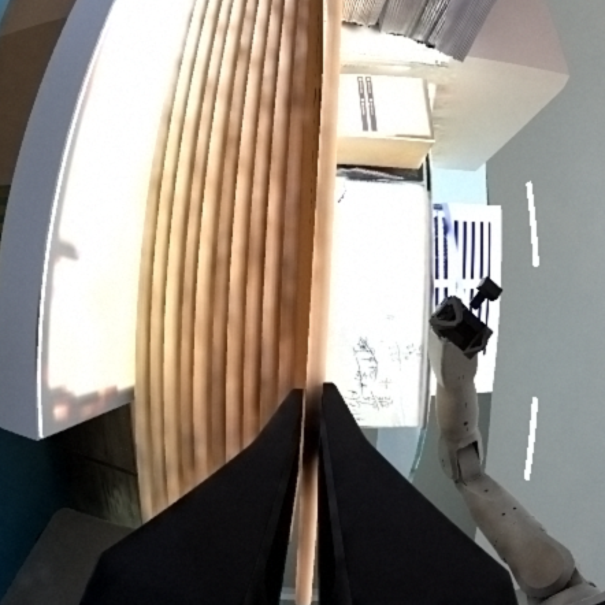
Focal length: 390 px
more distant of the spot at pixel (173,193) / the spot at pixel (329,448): The spot at pixel (173,193)
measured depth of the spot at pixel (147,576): 1.5 inches
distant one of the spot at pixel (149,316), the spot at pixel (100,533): The spot at pixel (100,533)
